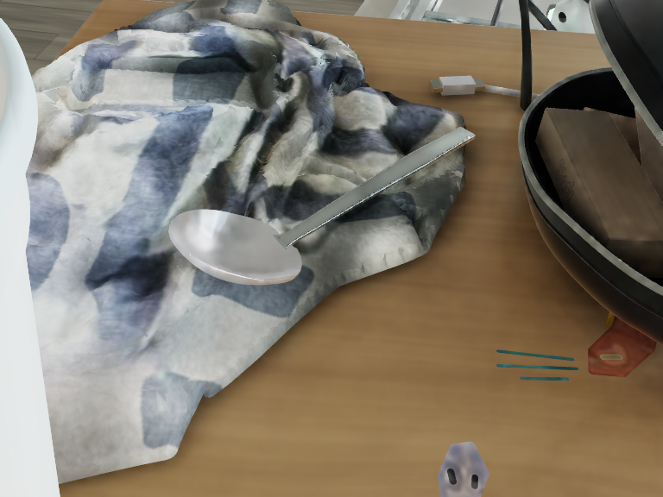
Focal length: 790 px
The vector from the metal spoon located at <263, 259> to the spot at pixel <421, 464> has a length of 3.1 in.
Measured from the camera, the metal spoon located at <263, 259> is 9.8 in away.
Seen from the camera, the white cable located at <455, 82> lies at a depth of 14.5 in.
